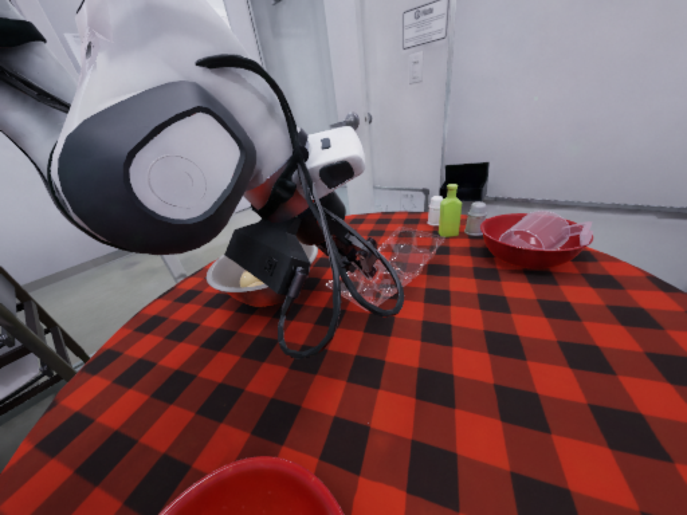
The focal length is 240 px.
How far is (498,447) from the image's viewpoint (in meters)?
0.22

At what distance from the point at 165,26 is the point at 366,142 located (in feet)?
4.34

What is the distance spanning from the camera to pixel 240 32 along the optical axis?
1.49m

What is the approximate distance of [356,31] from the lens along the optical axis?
3.625 ft

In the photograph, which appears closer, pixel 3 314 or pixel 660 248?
pixel 3 314

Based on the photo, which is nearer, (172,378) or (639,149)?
(172,378)

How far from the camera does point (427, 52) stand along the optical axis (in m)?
1.13

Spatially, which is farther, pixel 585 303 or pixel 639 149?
pixel 639 149

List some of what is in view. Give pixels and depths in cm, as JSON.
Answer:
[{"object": "red bowl", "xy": [501, 224], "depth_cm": 51.1}, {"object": "grey shaker", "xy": [471, 228], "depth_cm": 56.0}, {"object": "green bottle", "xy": [444, 230], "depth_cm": 56.6}]

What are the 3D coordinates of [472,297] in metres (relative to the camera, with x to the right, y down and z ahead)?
(0.209, 0.064, 0.390)

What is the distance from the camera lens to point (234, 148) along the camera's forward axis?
0.536 feet

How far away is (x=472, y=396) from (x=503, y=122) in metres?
1.25

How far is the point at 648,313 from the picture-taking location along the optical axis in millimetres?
321

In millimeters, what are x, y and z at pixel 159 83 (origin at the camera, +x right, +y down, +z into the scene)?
(-109, -102, 143)

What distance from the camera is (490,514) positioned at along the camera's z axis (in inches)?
7.27

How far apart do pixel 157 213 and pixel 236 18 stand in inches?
79.21

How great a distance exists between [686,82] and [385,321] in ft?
4.18

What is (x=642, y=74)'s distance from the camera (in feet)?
2.65
